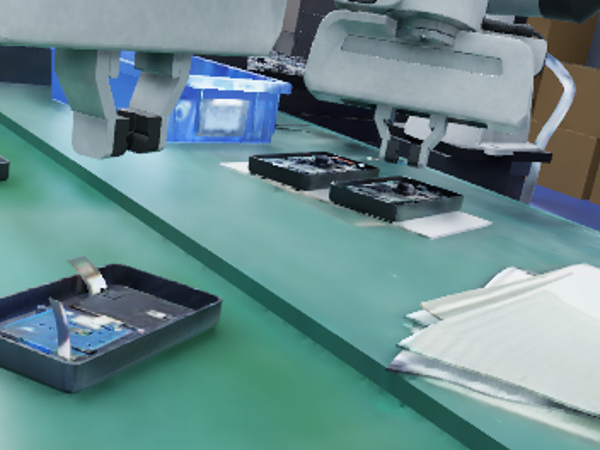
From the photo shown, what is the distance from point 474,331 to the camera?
18.37 inches

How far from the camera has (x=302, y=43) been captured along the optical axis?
1966mm

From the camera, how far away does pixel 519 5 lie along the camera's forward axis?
30.64 inches

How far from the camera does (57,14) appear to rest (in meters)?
0.305

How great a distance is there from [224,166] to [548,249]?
1.047 feet

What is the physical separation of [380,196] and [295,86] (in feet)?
2.458

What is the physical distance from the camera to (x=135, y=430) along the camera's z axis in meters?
0.350

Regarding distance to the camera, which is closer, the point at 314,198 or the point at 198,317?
the point at 198,317

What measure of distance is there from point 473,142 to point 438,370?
79.1 cm

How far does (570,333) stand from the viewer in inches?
19.24

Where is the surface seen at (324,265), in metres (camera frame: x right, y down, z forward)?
(0.017, 0.028, 0.573)

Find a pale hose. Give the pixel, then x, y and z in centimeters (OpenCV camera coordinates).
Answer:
[558, 70], at (58.7, -35.1, 187.2)

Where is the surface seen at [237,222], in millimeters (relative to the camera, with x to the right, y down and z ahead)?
(-47, -1, 642)

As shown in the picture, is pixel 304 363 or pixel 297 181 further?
pixel 297 181

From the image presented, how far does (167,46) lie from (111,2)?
1.64 inches

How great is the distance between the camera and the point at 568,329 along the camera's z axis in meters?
0.494

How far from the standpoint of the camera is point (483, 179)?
3.950 ft

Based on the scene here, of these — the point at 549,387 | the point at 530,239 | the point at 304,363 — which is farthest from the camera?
the point at 530,239
